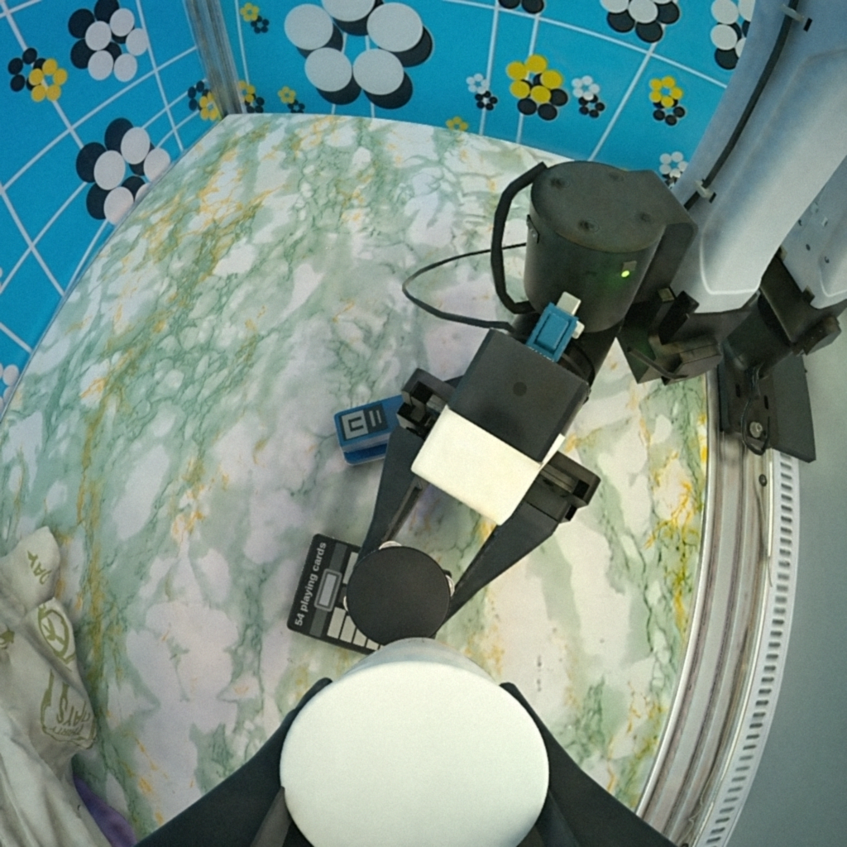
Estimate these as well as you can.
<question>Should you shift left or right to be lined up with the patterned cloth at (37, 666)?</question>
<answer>Left for the patterned cloth at (37, 666).</answer>
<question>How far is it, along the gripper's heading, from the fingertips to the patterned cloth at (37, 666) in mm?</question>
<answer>65 millimeters or so.</answer>
